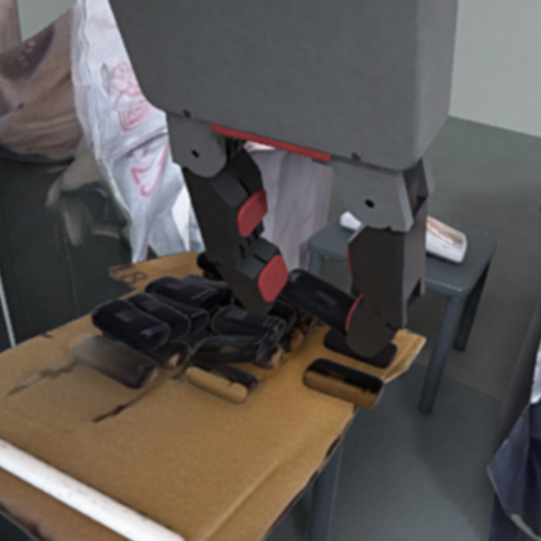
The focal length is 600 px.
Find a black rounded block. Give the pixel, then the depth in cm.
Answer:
(315, 297), 47.7 cm

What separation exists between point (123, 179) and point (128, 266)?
0.205 meters

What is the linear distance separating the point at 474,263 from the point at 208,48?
824 millimetres

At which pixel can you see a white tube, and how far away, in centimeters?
(17, 461), 46.8 centimeters

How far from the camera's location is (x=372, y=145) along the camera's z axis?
297mm

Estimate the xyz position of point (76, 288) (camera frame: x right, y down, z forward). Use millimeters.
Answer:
(-320, 31, 1029)

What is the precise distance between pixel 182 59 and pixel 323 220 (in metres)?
0.869

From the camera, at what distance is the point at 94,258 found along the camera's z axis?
978 millimetres

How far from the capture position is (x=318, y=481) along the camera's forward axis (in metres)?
0.719

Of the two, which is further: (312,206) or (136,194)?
(312,206)

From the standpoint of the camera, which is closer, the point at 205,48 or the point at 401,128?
the point at 401,128

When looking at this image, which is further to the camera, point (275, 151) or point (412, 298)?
point (275, 151)

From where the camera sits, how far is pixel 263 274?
0.462m

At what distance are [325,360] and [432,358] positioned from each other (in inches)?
18.96

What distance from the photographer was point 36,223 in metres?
0.998

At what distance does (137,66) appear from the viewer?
1.162 feet

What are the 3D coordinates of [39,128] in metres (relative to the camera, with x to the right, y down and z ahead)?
(-0.338, -0.208, 0.936)

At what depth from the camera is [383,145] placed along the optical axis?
11.53 inches

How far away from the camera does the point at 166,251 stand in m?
0.968
